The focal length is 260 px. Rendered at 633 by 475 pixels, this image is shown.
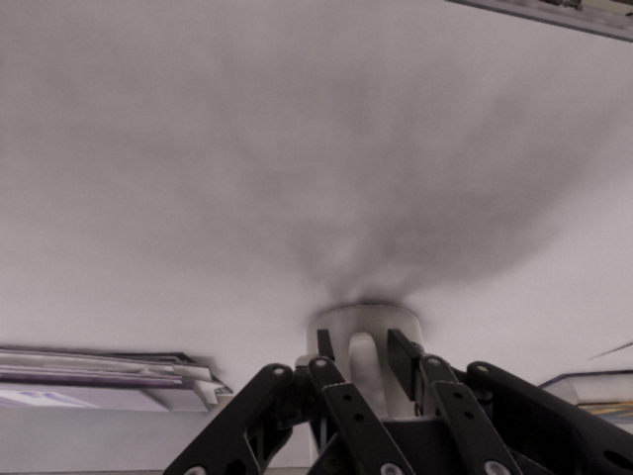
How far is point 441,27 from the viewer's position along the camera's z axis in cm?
7.3

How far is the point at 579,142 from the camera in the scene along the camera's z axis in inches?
3.94

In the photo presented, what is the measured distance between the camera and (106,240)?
0.462 ft

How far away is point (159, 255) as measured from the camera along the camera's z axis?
15.2 cm

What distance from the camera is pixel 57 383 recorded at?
0.899 feet

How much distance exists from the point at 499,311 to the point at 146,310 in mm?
288

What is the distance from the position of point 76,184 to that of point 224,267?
0.080 meters

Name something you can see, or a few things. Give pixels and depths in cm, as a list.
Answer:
- purple magazine [149,381]: 28.1 cm

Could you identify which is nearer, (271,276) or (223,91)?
(223,91)

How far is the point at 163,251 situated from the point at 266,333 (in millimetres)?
136

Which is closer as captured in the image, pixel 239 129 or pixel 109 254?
pixel 239 129

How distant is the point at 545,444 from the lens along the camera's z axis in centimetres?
9.3

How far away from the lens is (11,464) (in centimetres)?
38.9

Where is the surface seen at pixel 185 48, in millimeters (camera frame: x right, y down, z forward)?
(-38, -55, 76)

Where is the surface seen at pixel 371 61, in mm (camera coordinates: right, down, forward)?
(17, -53, 79)

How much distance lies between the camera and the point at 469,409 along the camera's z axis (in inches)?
3.21

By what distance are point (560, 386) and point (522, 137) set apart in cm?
50.7
